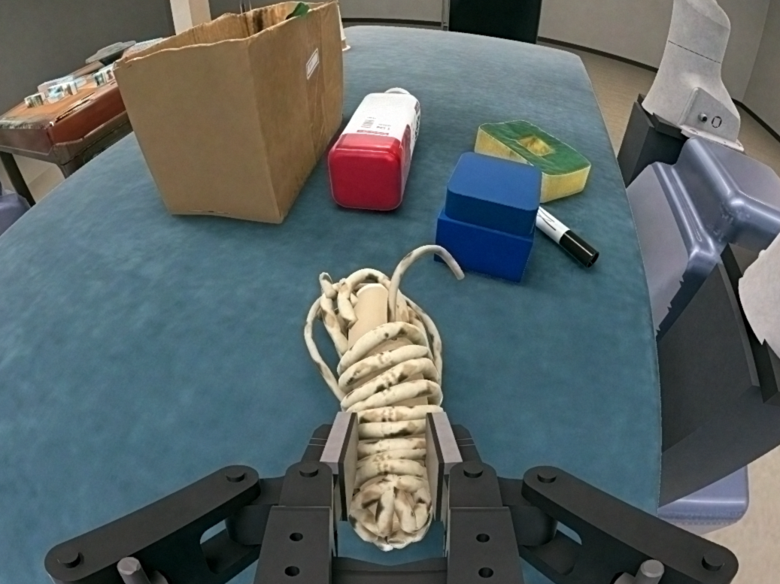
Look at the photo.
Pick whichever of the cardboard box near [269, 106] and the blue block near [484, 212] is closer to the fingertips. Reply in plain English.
Nearer: the blue block
